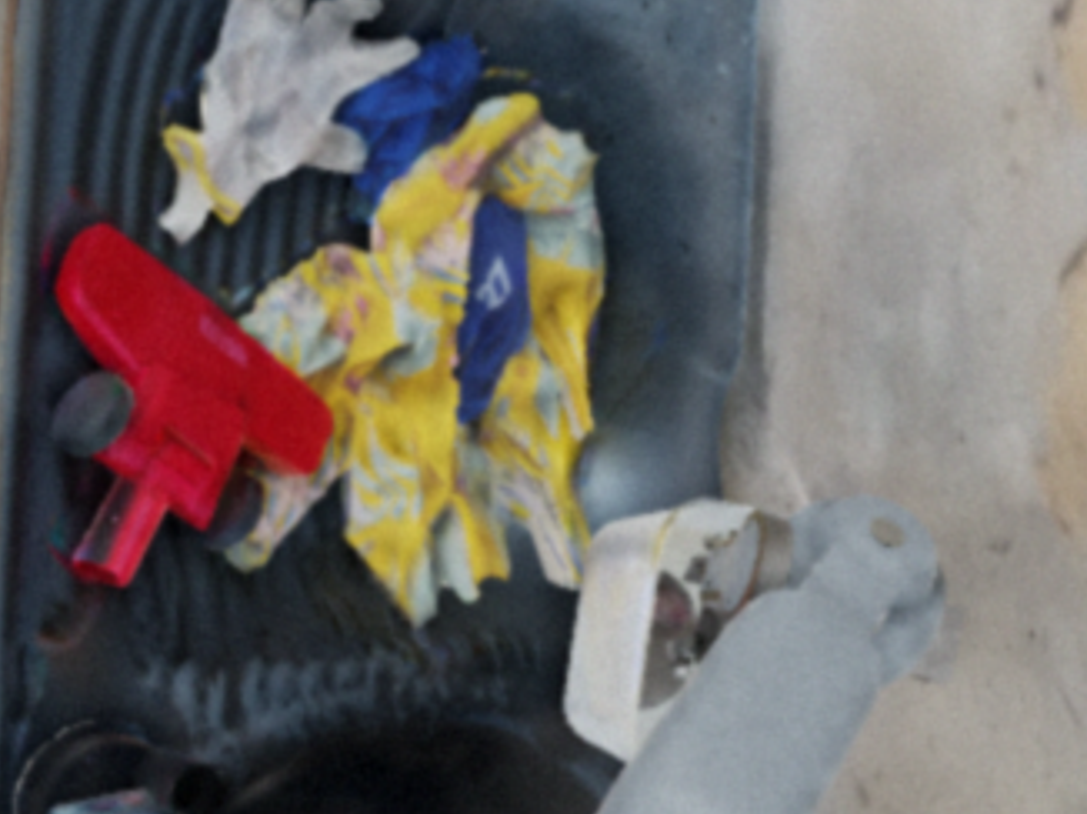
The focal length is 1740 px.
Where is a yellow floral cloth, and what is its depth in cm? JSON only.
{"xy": [378, 395], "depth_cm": 118.3}
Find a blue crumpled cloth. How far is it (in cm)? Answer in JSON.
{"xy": [391, 115], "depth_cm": 117.8}
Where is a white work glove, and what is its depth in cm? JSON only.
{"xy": [265, 88], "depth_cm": 111.4}
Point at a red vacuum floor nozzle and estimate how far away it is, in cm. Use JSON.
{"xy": [201, 361], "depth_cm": 104.5}
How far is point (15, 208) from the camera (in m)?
0.98
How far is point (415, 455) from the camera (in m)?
1.19
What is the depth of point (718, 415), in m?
1.22
